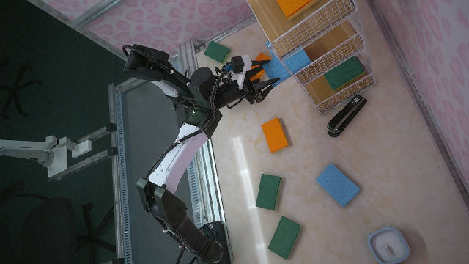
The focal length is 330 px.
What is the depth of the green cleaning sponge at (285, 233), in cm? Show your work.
Actual size ~ 11.5 cm
Edges: (277, 254), (292, 220)
Apparent size = sqrt((292 - 277)**2 + (254 - 220)**2) = 37 px
Depth = focal length * actual size / apparent size = 330 * 11.5 / 37 = 102.6 cm
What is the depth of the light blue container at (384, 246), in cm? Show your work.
Actual size ~ 9.1 cm
Edges: (372, 253), (403, 238)
Apparent size = sqrt((403 - 372)**2 + (253 - 238)**2) = 34 px
Depth = focal length * actual size / apparent size = 330 * 9.1 / 34 = 88.3 cm
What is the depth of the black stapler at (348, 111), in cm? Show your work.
Actual size ~ 15.5 cm
Edges: (329, 134), (361, 96)
Apparent size = sqrt((361 - 329)**2 + (134 - 96)**2) = 50 px
Depth = focal length * actual size / apparent size = 330 * 15.5 / 50 = 102.3 cm
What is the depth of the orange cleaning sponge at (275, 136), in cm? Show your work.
Actual size ~ 11.5 cm
Edges: (269, 121), (280, 150)
Apparent size = sqrt((280 - 269)**2 + (150 - 121)**2) = 31 px
Depth = focal length * actual size / apparent size = 330 * 11.5 / 31 = 122.4 cm
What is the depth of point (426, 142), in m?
0.941
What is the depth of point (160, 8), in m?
1.322
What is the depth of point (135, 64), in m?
1.003
